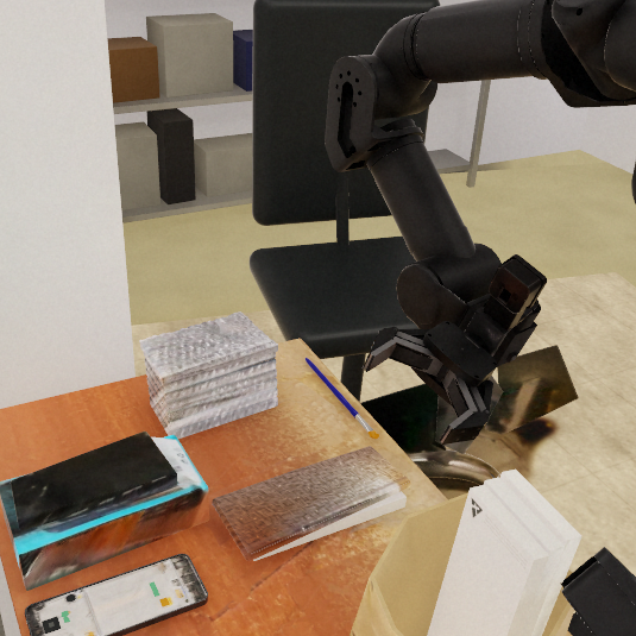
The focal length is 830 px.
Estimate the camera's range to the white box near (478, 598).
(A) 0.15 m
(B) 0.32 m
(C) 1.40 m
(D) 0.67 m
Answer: D
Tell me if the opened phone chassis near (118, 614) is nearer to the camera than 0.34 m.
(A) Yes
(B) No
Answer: B
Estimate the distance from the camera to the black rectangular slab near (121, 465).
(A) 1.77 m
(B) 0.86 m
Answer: B
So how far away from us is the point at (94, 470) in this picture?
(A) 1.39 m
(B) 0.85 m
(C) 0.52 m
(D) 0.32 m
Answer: B
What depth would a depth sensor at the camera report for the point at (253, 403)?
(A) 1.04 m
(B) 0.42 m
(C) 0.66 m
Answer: A
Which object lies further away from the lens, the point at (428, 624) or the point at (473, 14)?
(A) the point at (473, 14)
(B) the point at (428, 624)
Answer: A
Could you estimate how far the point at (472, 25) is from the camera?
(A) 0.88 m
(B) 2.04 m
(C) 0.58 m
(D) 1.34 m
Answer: A
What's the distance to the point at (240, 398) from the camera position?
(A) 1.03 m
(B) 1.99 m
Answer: A
